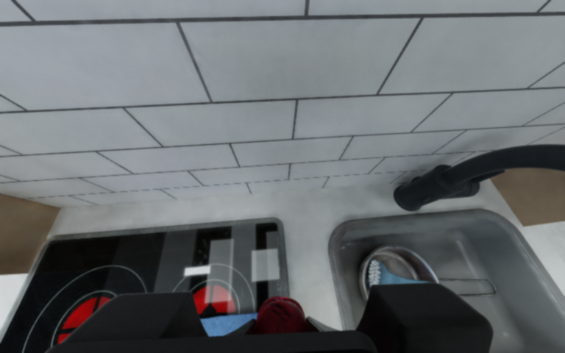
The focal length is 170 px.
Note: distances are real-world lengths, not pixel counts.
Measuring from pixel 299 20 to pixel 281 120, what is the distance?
0.178ft

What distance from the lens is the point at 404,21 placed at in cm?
7.1

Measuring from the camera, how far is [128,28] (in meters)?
0.065

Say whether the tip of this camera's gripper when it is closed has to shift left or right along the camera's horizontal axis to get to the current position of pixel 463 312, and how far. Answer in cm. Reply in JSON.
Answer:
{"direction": "right", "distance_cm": 4.0}

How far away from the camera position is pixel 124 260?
0.190 metres

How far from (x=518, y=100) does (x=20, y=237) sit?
468 mm

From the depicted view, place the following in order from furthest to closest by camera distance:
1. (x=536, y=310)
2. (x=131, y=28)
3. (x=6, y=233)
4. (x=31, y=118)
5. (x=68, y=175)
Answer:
1. (x=536, y=310)
2. (x=6, y=233)
3. (x=68, y=175)
4. (x=31, y=118)
5. (x=131, y=28)

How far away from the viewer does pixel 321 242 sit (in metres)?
0.206

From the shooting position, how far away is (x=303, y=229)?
0.212m

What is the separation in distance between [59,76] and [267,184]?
165 millimetres

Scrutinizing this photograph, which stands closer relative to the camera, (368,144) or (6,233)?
(368,144)

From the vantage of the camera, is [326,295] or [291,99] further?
[326,295]

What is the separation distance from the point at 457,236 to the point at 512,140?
169mm

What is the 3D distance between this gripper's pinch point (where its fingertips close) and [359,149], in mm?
156

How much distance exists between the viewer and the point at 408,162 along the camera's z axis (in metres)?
0.188

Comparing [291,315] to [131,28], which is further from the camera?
[291,315]

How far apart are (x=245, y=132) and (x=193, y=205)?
0.505 feet

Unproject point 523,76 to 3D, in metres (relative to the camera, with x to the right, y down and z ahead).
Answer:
(0.143, -0.060, 0.100)

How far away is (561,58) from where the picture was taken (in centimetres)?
9.2

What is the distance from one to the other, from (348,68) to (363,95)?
0.076 feet

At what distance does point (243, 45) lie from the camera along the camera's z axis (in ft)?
0.241

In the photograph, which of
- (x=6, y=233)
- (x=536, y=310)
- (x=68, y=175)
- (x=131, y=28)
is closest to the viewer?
(x=131, y=28)

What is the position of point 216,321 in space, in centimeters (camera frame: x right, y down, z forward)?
(-6.4, 14.1, 16.4)

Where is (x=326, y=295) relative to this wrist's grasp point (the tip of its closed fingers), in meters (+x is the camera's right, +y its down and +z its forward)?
(0.049, 0.020, 0.057)

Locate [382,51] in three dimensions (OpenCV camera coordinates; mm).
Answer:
(48, -60, 81)

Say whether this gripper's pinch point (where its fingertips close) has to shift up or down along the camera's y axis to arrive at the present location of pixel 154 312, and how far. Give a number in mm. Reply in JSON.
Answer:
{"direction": "up", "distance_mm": 80}

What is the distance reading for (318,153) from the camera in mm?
156
